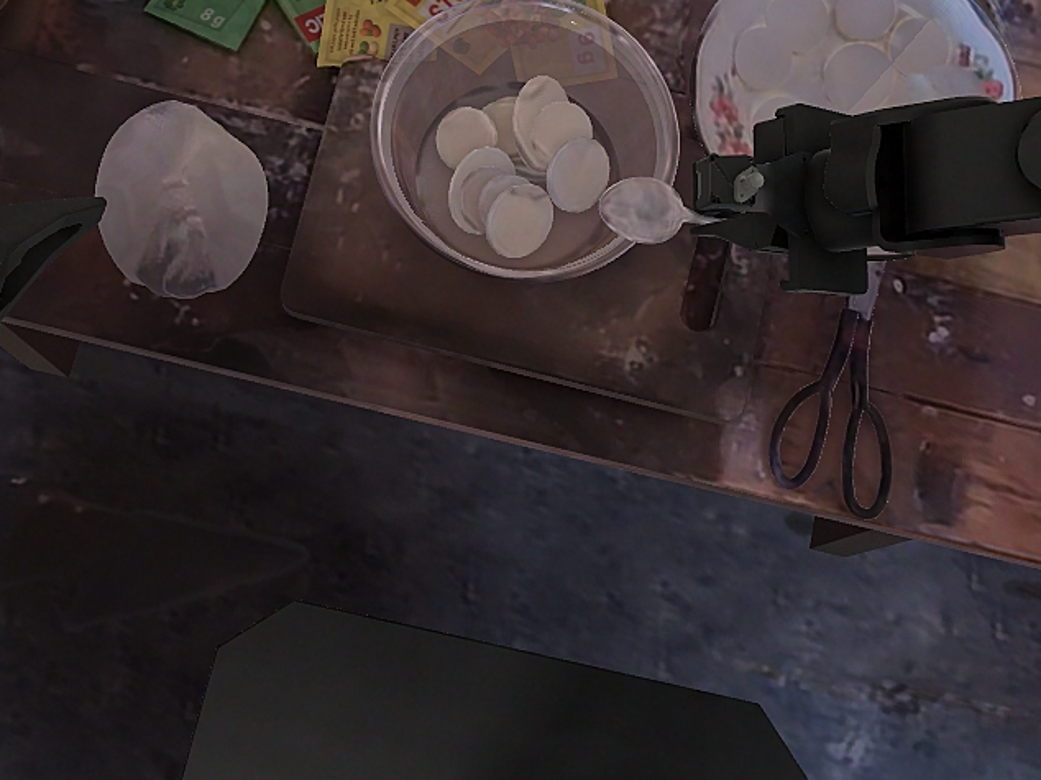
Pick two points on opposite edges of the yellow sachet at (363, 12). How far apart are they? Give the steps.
Actual span ~ 5.0 cm
Endpoints: (325, 7), (400, 18)
Span in pixels = sqrt((400 - 325)**2 + (18 - 7)**2) = 76 px
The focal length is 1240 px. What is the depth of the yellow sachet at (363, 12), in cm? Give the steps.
Distance = focal length * actual span / span in pixels = 1240 * 5.0 / 76 = 81.6 cm
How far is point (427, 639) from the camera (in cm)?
124.6
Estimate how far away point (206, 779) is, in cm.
119.8
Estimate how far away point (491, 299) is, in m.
0.784
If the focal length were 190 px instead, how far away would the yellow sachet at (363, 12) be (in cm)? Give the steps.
Distance = focal length * actual span / span in pixels = 190 * 5.0 / 76 = 12.5 cm
